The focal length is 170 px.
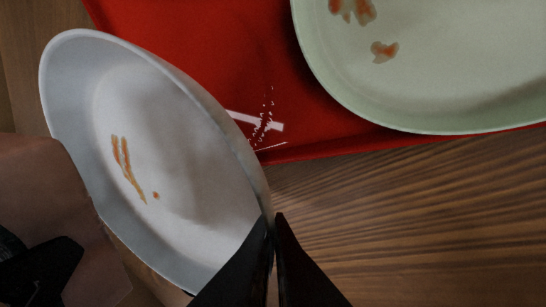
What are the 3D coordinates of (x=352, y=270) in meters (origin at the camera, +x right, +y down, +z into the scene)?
(0.100, 0.146, 0.217)

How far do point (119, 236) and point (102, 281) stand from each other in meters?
0.09

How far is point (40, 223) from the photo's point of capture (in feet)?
0.22

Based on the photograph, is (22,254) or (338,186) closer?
(22,254)

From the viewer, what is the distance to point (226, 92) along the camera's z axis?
18.0cm

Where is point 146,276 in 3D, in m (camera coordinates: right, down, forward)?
(-0.444, 0.432, 0.610)

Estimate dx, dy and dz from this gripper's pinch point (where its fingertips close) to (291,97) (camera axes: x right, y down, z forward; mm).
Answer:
(17, -87, 57)

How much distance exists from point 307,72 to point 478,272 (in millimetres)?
236

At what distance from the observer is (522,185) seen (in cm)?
12.1

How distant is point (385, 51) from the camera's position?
4.55 inches

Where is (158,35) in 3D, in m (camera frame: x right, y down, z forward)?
(-0.121, -0.125, 0.184)

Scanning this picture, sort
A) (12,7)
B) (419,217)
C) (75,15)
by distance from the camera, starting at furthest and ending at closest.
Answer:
1. (12,7)
2. (75,15)
3. (419,217)

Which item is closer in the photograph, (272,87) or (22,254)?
(22,254)

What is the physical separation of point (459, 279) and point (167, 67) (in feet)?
0.94

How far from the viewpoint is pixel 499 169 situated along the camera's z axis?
0.12 meters

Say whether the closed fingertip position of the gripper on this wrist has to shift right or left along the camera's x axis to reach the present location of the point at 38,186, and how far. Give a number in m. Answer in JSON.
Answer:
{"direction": "left", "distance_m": 0.087}

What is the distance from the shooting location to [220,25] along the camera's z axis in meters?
0.15

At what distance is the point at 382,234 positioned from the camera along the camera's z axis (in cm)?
18.0

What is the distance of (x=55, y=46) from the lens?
0.08 meters

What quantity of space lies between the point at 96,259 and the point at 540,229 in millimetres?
287

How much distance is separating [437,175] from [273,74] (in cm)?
15.8

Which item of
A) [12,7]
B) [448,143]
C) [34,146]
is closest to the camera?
[34,146]

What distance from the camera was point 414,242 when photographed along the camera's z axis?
0.17 meters

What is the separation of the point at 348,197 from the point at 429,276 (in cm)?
11.7

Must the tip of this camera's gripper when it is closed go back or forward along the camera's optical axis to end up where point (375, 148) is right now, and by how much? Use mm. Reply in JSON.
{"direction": "forward", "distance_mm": 36}

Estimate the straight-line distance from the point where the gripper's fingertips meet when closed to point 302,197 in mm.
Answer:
112

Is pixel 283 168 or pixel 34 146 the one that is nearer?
pixel 34 146
